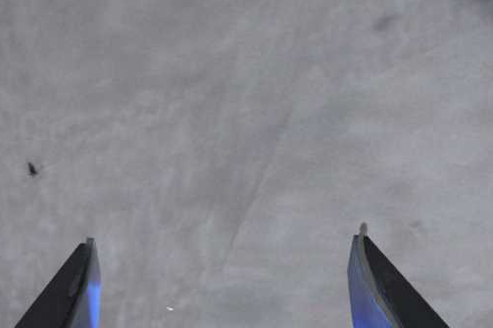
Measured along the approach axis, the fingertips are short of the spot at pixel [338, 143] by 10.7 centimeters.
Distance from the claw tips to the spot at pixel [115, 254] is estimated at 15.3 centimeters.
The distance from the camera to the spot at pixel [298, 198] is 25.9 centimeters.
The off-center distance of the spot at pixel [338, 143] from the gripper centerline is 4.8 centimeters right.
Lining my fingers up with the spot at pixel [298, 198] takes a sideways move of 3.4 centimeters right.
